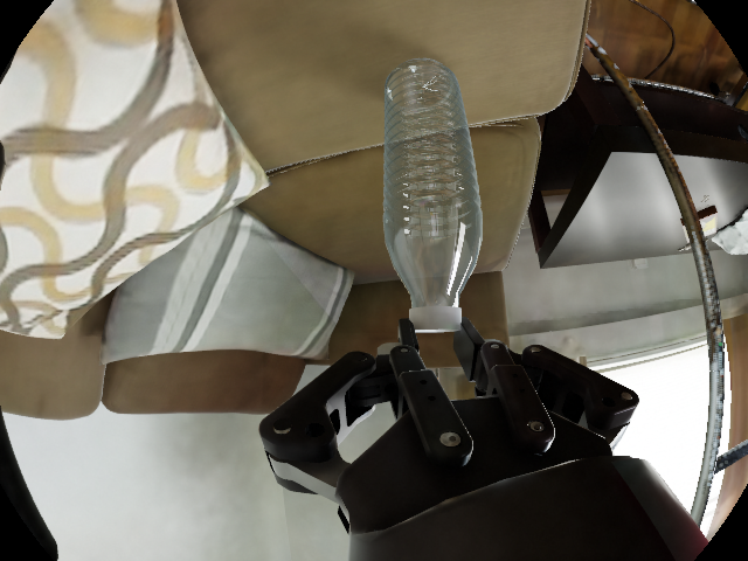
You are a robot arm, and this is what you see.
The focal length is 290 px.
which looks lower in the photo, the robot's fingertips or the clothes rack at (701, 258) The robot's fingertips
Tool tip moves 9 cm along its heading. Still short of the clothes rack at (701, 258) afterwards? No
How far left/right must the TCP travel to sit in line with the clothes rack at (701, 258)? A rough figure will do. Right by 34 cm
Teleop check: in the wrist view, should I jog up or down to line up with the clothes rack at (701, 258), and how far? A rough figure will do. Up by 5 cm
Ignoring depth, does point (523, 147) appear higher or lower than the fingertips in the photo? Higher
